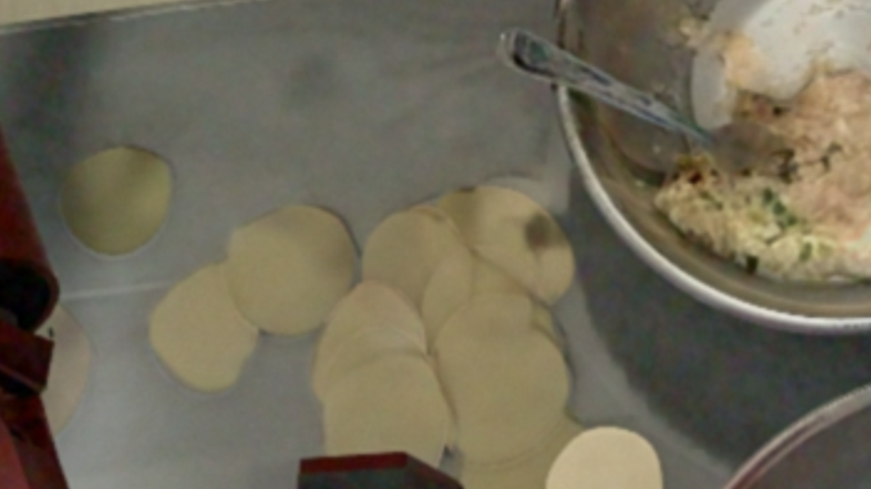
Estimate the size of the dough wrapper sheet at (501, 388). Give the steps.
Actual span ≈ 7.7 cm
Edge pixels: (486, 298), (514, 459)
Apparent span = √((514 − 486)² + (459 − 298)²) = 163 px
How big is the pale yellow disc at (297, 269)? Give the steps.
Actual span ≈ 6.4 cm
Edge pixels: (226, 282), (354, 260)
Apparent span = √((354 − 226)² + (282 − 260)²) = 130 px
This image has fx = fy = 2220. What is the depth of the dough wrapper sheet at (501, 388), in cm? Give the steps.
Depth = focal length × actual span / apparent span = 2220 × 7.7 / 163 = 104.9 cm
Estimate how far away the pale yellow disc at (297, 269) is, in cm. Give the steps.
Depth = focal length × actual span / apparent span = 2220 × 6.4 / 130 = 109.3 cm
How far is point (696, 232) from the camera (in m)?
1.047
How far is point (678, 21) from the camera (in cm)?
110.0
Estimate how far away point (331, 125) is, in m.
1.117
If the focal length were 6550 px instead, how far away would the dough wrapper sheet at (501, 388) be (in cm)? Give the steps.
Depth = focal length × actual span / apparent span = 6550 × 7.7 / 163 = 309.4 cm
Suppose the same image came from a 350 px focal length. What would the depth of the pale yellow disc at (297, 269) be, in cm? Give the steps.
Depth = focal length × actual span / apparent span = 350 × 6.4 / 130 = 17.2 cm
